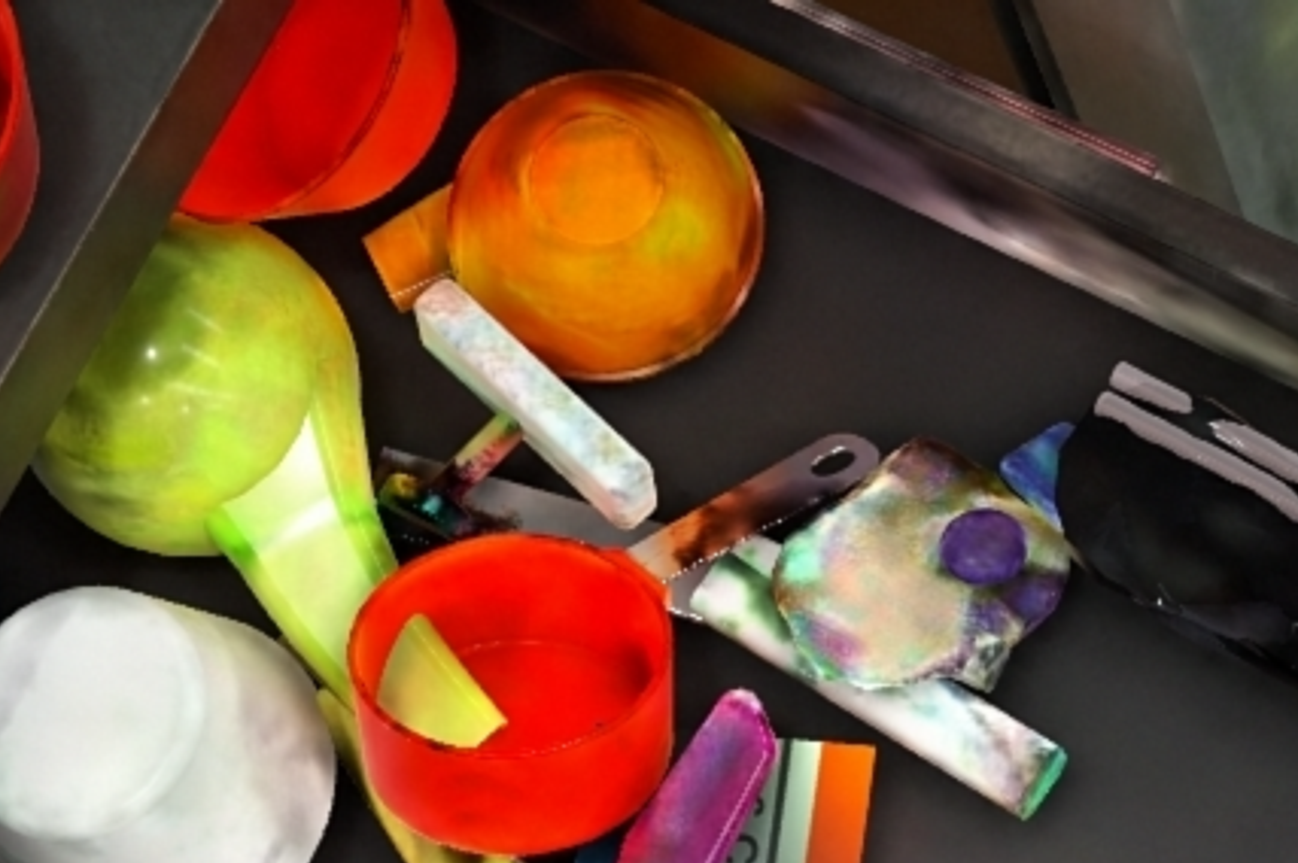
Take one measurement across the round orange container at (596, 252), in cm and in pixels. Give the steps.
True span ≈ 7.4 cm
Edges: (480, 128), (693, 355)
Span in the image = sqrt((693 - 480)^2 + (355 - 128)^2) = 311 px
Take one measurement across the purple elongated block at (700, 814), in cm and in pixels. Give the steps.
True span ≈ 2.1 cm
Edges: (657, 791), (738, 835)
Span in the image = sqrt((738 - 657)^2 + (835 - 791)^2) = 92 px
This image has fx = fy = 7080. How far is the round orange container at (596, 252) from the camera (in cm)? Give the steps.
Distance from the camera = focal length * true span / span in the image = 7080 * 7.4 / 311 = 168.5 cm
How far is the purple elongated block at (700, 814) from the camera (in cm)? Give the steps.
Distance from the camera = focal length * true span / span in the image = 7080 * 2.1 / 92 = 161.6 cm
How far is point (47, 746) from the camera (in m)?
1.61
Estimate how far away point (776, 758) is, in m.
1.62
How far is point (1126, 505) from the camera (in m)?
1.64
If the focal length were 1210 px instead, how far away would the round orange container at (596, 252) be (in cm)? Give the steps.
Distance from the camera = focal length * true span / span in the image = 1210 * 7.4 / 311 = 28.8 cm
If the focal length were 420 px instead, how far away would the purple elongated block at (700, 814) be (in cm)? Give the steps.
Distance from the camera = focal length * true span / span in the image = 420 * 2.1 / 92 = 9.6 cm
